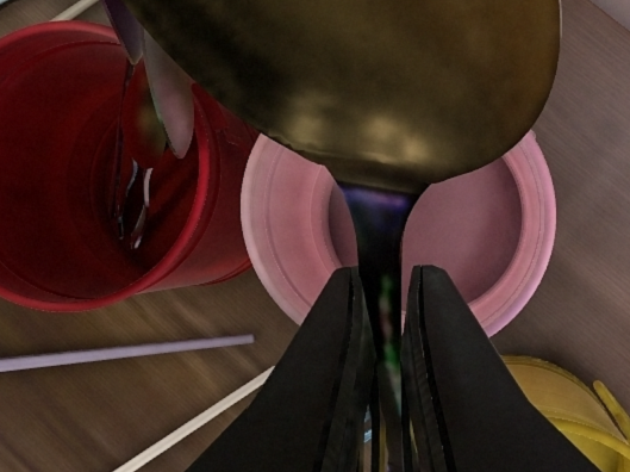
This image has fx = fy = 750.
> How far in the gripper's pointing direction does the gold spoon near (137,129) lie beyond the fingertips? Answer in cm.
11 centimetres.
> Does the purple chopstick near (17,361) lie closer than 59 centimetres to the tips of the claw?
Yep.
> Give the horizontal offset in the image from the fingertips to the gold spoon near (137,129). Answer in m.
Left 0.07 metres.
